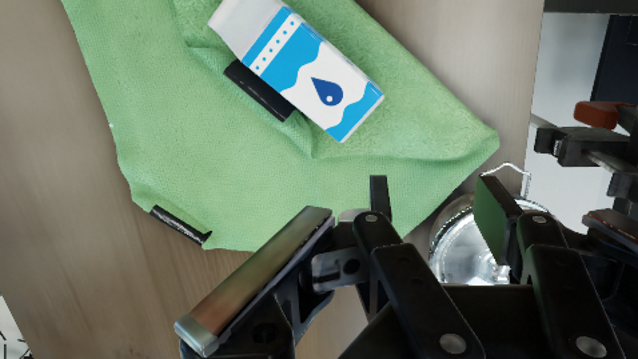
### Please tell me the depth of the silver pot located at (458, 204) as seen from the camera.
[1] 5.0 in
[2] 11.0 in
2

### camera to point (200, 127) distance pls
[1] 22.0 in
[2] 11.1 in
2

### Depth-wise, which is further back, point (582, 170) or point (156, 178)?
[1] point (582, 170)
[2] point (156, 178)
1

